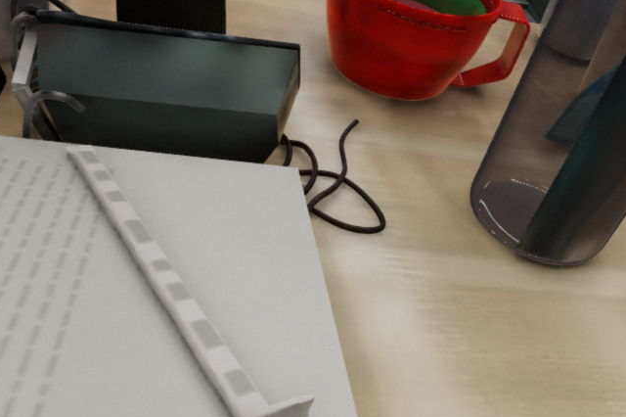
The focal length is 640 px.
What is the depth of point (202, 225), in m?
0.289
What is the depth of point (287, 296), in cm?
25.6
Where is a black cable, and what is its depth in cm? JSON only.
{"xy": [289, 145], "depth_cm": 42.1}
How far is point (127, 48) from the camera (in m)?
0.353
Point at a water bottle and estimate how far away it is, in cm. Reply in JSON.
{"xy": [552, 154], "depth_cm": 35.4}
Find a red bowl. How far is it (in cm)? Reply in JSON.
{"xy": [416, 66], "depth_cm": 47.9}
